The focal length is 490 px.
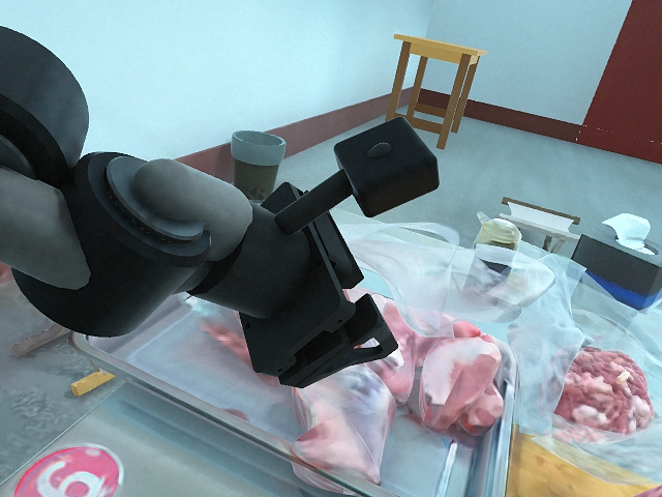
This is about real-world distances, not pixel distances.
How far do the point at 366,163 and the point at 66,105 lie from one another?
0.427ft

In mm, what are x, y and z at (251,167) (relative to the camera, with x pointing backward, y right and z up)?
(-2105, -342, 351)

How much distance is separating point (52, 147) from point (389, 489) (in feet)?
1.295

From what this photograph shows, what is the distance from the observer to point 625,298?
2.302 ft

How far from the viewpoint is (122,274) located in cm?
16.7

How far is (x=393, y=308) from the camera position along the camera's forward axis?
61.4 centimetres

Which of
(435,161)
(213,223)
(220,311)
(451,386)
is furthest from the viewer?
(220,311)

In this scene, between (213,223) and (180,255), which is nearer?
(180,255)

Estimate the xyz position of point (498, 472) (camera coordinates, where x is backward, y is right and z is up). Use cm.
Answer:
(-42.7, 14.7, -19.7)

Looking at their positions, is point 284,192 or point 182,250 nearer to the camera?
point 182,250

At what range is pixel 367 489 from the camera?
1.270ft

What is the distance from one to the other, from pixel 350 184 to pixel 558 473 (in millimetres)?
377

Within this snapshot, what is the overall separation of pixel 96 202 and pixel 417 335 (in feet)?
1.512

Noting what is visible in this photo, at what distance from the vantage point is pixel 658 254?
71.3 cm

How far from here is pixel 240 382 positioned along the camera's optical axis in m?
0.515

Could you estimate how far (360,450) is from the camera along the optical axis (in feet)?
1.349

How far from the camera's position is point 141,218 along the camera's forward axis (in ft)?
0.545

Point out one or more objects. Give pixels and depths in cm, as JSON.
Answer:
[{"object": "bin", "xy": [253, 146], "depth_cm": 204.8}, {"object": "meat chunk", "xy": [453, 374], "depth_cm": 51.3}, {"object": "white stool", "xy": [520, 211], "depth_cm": 185.1}, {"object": "clear plastic bag", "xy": [438, 303], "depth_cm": 47.1}]
